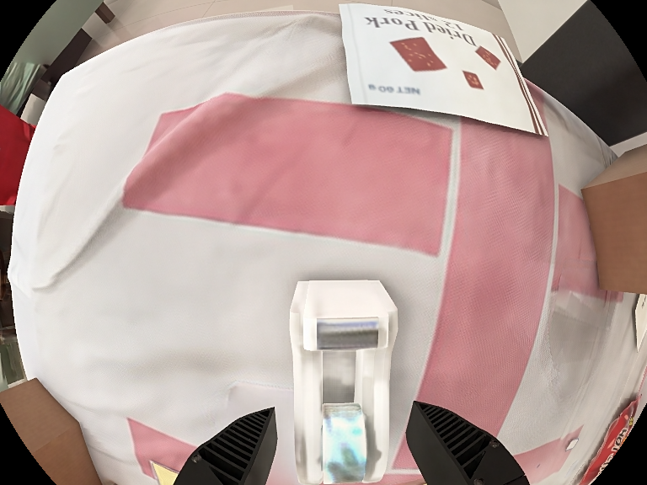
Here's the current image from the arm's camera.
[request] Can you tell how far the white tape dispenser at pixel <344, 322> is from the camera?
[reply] The camera is 8.3 cm from the white tape dispenser at pixel <344, 322>.
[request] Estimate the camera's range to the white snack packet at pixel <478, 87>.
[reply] Estimated at 13.1 cm.
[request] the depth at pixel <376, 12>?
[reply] Looks like 13.8 cm.
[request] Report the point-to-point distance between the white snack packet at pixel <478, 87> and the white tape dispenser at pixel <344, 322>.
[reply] Roughly 18.2 cm in a straight line.
